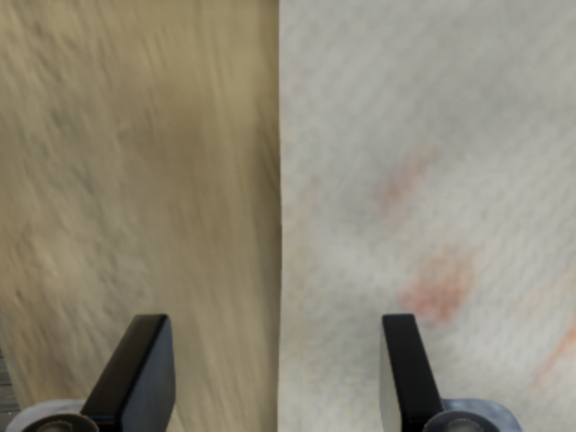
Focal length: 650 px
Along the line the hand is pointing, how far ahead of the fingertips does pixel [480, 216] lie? It's 2.2 cm.
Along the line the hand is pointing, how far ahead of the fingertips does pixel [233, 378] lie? It's 2.5 cm.
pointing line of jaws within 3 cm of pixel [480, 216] No.
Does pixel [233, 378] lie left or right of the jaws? Easy: left.
